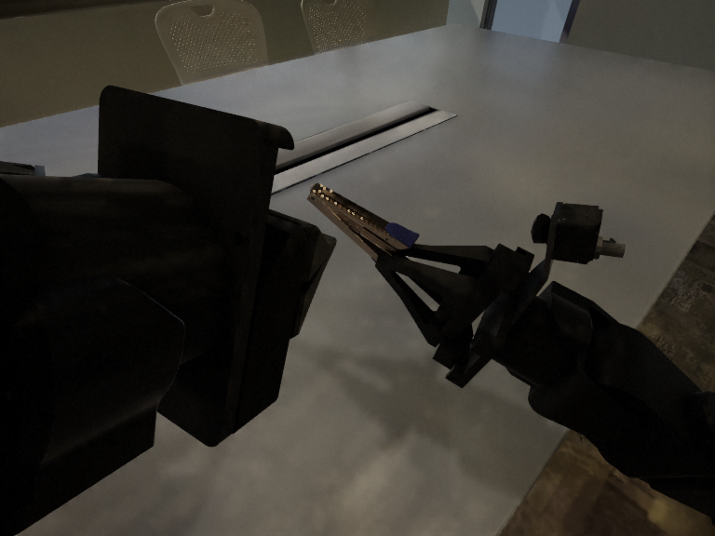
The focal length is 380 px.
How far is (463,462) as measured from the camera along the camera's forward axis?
1.079 feet

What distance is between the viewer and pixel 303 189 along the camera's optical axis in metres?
0.661

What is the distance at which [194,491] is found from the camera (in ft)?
1.024

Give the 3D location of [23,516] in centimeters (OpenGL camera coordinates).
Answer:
(-6.5, -4.8, -7.3)

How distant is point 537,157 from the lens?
2.460 feet

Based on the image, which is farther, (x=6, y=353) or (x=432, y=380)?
(x=432, y=380)

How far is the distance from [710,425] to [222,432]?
28.3 cm

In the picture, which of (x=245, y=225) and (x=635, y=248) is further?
(x=635, y=248)

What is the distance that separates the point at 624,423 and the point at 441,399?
0.167 m

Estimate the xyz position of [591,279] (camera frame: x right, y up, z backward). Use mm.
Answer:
(310, -15, -497)

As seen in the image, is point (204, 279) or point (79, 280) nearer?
point (79, 280)

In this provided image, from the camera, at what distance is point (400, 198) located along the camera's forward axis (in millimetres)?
640

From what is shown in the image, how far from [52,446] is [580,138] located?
0.976 meters

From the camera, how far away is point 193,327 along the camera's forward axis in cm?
9.7

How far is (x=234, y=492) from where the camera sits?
0.312 metres

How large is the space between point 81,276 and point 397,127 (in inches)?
33.66

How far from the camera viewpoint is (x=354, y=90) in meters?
1.040
